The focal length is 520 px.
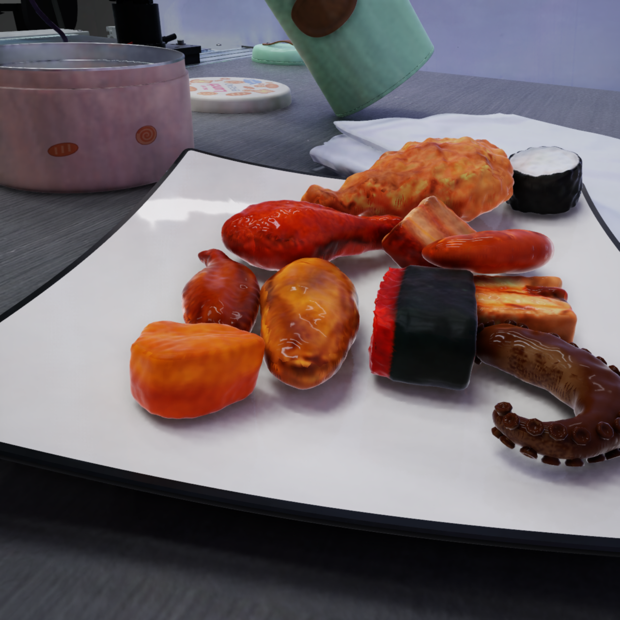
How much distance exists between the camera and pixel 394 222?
217mm

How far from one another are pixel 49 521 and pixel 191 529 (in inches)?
1.31

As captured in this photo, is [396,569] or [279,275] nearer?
[396,569]

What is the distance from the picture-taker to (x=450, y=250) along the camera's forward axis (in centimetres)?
17.4

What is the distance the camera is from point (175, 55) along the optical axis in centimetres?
35.7

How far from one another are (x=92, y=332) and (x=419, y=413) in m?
0.101

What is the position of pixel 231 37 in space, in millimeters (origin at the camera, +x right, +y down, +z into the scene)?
(-155, -536, 1021)

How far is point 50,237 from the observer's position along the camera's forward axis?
25.3 cm

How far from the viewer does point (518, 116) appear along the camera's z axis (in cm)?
43.4

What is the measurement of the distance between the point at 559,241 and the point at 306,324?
14.5cm

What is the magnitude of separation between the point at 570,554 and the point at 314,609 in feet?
0.198

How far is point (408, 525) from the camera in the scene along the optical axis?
4.02 inches

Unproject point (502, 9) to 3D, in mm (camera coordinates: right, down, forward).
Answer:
(291, -455, 786)

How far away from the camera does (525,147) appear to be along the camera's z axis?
0.352 meters

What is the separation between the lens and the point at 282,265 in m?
0.199

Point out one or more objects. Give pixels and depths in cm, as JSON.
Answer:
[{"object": "seaweed sushi", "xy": [415, 297], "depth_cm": 15.1}, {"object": "golden brown oval food", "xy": [295, 344], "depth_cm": 13.8}, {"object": "white rice sushi", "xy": [556, 180], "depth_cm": 23.6}]

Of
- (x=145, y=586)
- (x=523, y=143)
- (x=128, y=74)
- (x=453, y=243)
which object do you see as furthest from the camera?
(x=523, y=143)

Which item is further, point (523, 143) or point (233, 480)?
point (523, 143)
